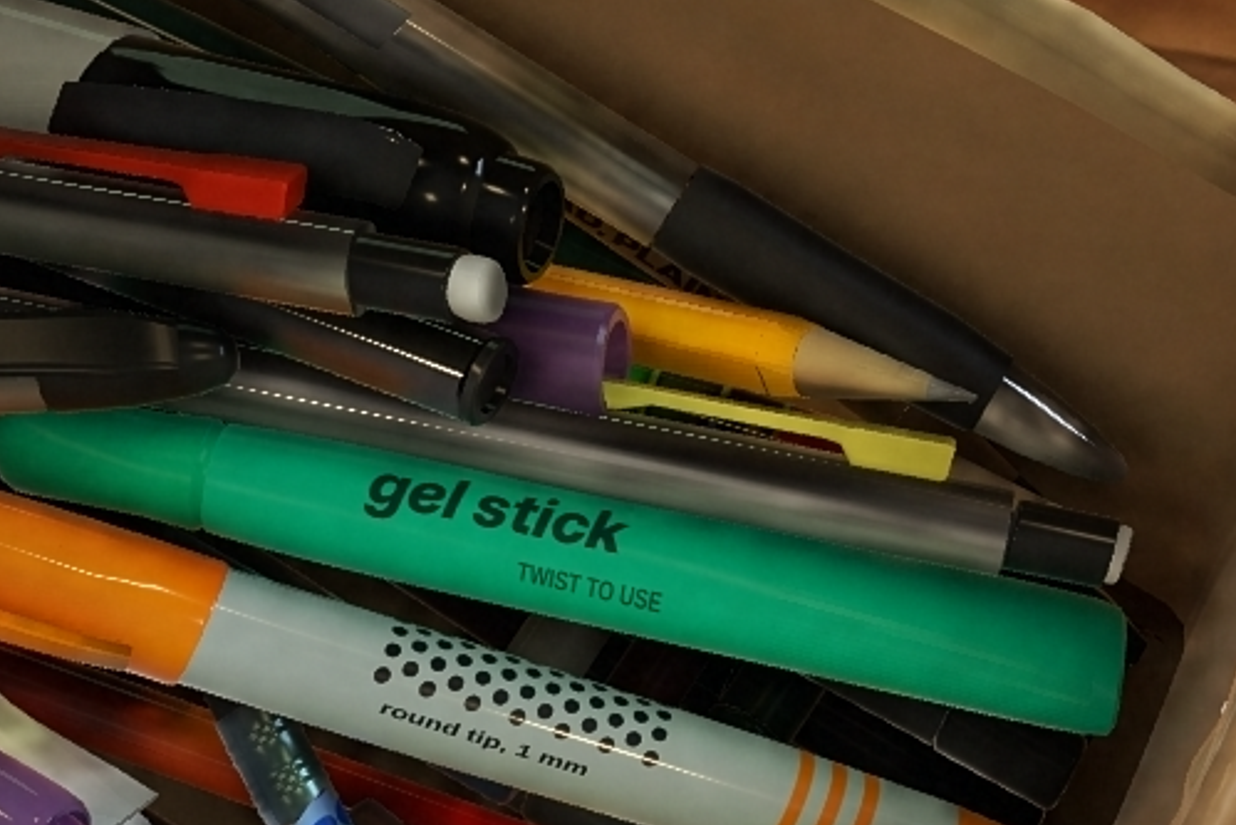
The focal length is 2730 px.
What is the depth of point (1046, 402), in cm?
27.4
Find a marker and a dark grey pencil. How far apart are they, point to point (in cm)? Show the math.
Marker: at (635, 761), depth ≈ 26.3 cm
Dark grey pencil: at (266, 234), depth ≈ 25.3 cm
Gap across the image ≈ 6.0 cm
Depth gap = 26.3 − 25.3 = 1.0 cm
Straight-line distance = √(gap across the image² + depth gap²) = √(6.0² + 1.0²) = 6.1 cm
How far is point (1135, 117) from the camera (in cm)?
23.5
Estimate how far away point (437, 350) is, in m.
0.26
